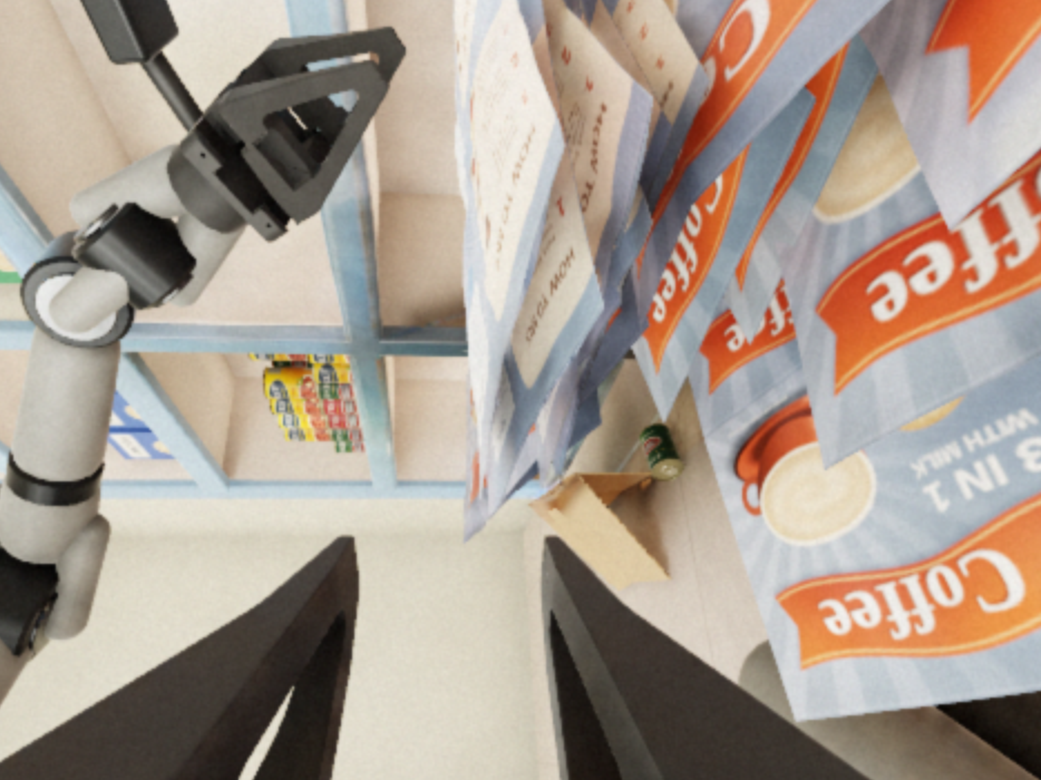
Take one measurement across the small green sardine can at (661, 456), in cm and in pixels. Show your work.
Actual size: about 9.5 cm
Endpoints: (649, 425), (671, 478)
Size in the image = sqrt((671 - 649)^2 + (478 - 425)^2) = 57 px
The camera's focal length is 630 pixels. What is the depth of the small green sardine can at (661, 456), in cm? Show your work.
Depth = focal length * actual size / size in the image = 630 * 9.5 / 57 = 105.0 cm
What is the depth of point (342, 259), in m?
0.706
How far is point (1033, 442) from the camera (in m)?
0.169
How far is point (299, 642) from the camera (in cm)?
9.0
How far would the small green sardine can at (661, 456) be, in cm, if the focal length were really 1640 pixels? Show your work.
Depth = focal length * actual size / size in the image = 1640 * 9.5 / 57 = 273.3 cm
